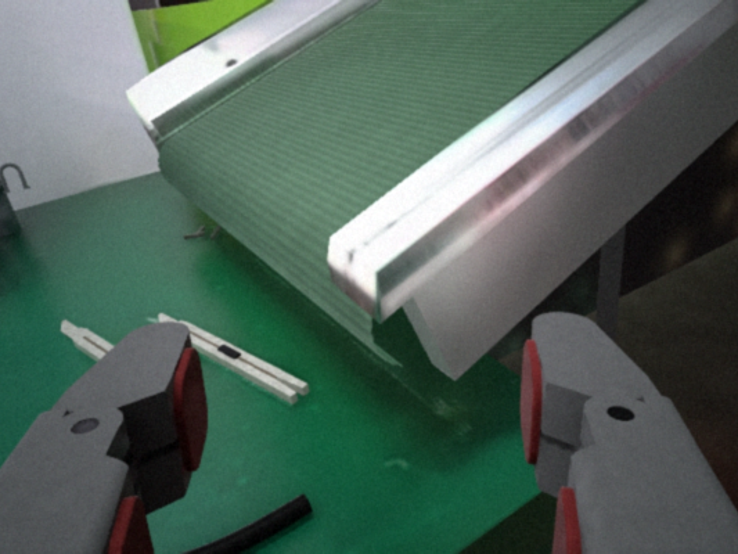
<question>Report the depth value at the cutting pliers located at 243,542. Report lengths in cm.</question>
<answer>26.0 cm</answer>
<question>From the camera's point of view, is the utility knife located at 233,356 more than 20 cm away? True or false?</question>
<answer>True</answer>
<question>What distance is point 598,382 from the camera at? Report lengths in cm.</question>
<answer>14.4 cm</answer>
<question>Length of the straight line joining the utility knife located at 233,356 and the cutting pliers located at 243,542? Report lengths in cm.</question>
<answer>14.9 cm</answer>
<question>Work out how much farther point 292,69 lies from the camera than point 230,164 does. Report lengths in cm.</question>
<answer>13.4 cm</answer>
